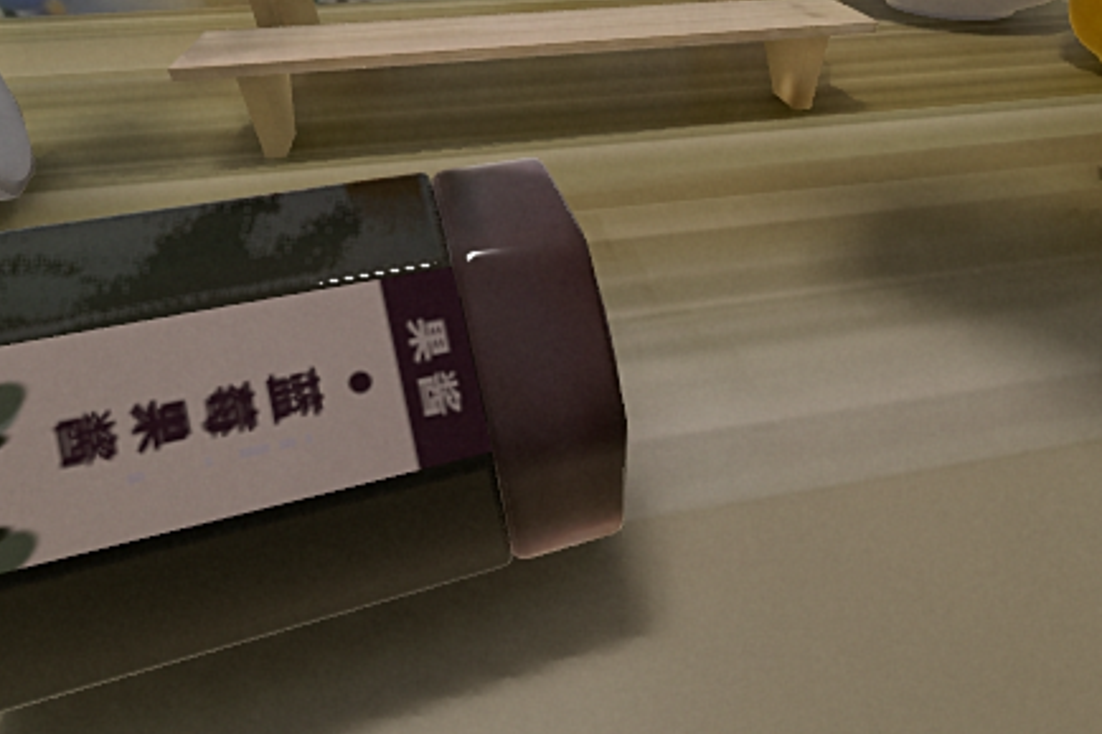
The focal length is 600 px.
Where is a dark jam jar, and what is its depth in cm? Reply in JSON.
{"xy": [135, 476], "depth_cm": 7.4}
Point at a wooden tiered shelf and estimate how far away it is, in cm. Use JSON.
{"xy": [288, 44], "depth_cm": 25.9}
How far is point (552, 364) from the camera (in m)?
0.086
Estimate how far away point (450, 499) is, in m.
0.086
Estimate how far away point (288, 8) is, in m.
0.307
